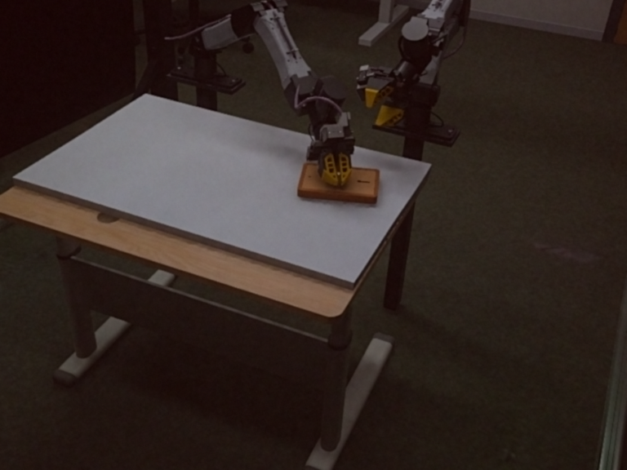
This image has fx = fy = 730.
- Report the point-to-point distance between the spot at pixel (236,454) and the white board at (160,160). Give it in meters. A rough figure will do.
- ~0.7 m
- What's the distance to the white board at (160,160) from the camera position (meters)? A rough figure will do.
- ~1.7 m
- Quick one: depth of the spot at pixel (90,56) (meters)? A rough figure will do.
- ~2.8 m
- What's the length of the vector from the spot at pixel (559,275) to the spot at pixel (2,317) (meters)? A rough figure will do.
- ~1.7 m
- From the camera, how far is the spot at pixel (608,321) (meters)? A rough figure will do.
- ~2.2 m
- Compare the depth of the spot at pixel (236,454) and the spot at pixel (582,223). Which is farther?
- The spot at pixel (582,223)
